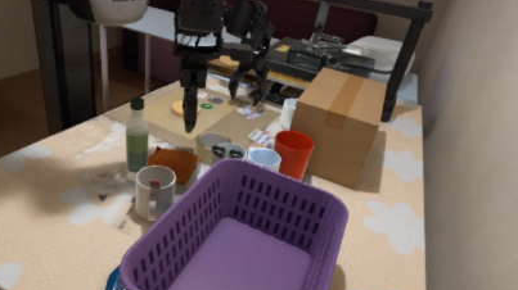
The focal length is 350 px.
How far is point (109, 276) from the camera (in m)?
0.574
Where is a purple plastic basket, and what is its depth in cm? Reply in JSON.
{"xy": [244, 252], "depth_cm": 67.4}
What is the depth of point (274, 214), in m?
0.704
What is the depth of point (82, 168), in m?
0.829
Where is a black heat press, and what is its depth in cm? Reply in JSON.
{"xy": [297, 68], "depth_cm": 124.6}
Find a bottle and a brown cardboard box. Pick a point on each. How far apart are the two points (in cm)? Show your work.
Bottle: pixel (139, 134), depth ≈ 74.8 cm
Brown cardboard box: pixel (336, 112), depth ≈ 84.0 cm
Gap across the image ≈ 45.0 cm
Depth gap = 84.0 - 74.8 = 9.2 cm
Straight-line distance = √(gap across the image² + depth gap²) = √(45.0² + 9.2²) = 45.9 cm
